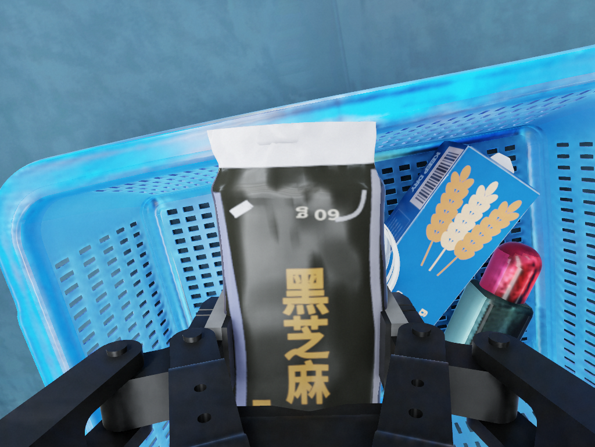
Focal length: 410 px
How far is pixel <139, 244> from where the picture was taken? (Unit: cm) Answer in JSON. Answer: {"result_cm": 30.2}
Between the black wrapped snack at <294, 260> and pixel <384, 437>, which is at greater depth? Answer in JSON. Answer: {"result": "black wrapped snack at <294, 260>"}
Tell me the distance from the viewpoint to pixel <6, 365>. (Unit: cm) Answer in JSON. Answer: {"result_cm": 33.1}
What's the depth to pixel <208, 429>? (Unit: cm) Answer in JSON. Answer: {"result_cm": 7.0}
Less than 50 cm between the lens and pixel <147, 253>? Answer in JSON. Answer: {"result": true}
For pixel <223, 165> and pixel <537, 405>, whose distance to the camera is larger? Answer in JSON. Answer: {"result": "pixel <223, 165>"}
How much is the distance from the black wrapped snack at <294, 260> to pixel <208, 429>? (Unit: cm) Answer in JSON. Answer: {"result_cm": 5.6}
